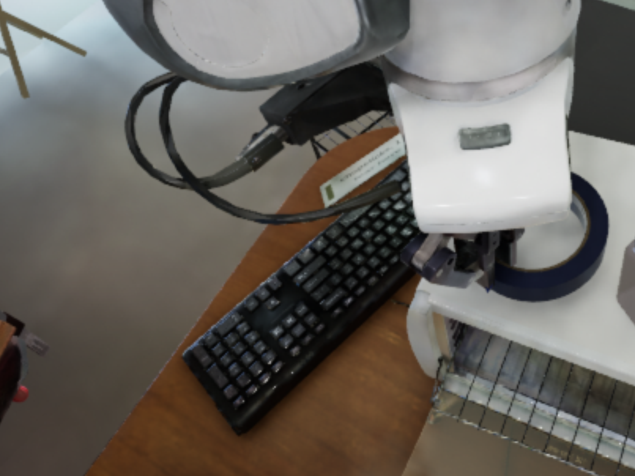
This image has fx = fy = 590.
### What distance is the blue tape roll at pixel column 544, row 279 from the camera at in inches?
roughly 16.0 inches

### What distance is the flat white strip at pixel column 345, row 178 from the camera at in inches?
roughly 32.7 inches

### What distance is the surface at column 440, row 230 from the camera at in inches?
roughly 9.6 inches

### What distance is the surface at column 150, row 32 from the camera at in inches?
roughly 8.3 inches

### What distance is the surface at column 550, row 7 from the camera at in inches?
roughly 8.4 inches

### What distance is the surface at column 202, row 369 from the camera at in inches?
roughly 28.3 inches

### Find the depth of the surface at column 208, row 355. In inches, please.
roughly 28.4 inches

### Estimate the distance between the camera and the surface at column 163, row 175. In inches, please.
roughly 12.7 inches

